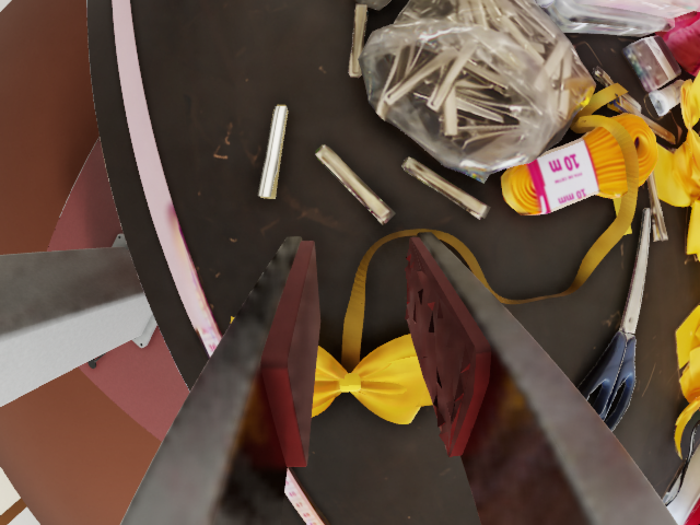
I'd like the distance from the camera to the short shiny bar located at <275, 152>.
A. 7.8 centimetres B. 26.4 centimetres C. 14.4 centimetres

C

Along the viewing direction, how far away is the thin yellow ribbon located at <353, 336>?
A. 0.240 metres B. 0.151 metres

B

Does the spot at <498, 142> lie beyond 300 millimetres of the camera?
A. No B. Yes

A

